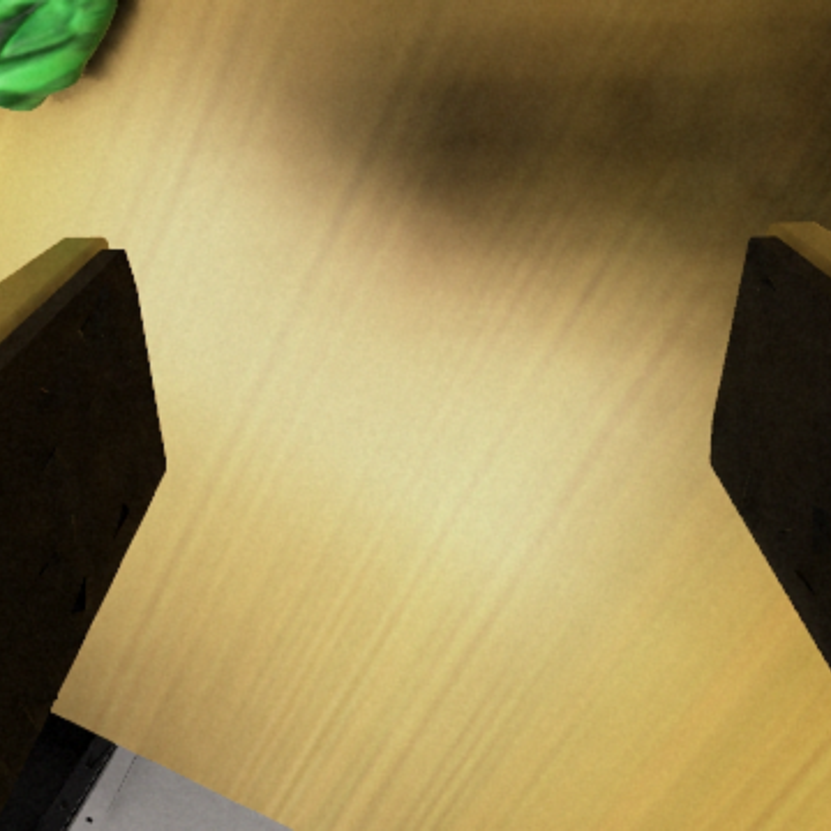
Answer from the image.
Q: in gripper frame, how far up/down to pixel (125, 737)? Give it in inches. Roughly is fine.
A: down 6 inches
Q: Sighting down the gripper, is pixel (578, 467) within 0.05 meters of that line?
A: no
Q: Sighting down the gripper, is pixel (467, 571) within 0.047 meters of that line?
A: no
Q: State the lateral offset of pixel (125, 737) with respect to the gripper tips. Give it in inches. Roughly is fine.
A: left 3 inches
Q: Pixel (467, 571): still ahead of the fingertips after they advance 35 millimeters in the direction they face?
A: yes
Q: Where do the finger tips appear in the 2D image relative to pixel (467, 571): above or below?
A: above
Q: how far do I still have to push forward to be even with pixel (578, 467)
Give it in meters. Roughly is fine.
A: 0.08 meters
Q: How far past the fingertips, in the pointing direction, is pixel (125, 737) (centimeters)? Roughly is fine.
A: 7 centimeters
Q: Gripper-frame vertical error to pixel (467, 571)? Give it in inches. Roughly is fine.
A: down 4 inches
